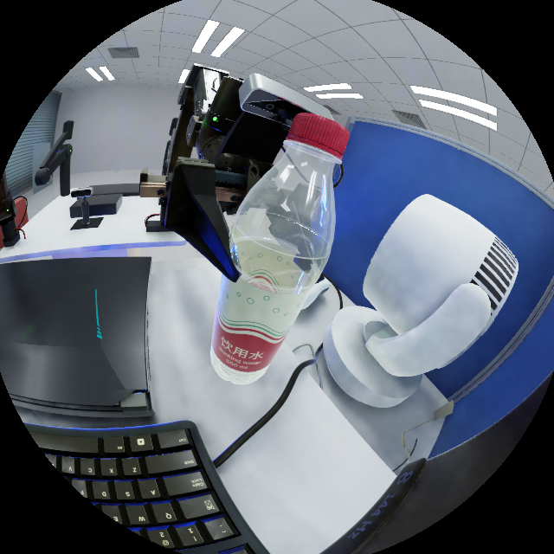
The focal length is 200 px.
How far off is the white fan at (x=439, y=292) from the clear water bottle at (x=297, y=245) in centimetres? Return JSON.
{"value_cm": 15.8}
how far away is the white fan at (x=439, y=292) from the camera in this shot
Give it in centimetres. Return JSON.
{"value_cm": 15.0}
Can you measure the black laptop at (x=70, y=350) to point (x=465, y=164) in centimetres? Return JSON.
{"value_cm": 62.4}
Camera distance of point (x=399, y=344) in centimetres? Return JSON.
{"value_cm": 18.0}
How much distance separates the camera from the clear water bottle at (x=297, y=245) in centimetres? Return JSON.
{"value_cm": 9.6}
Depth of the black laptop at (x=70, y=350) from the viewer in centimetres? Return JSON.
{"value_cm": 10.6}
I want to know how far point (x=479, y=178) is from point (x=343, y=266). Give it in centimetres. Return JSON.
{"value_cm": 39.4}
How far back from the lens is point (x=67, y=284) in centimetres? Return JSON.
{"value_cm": 15.9}
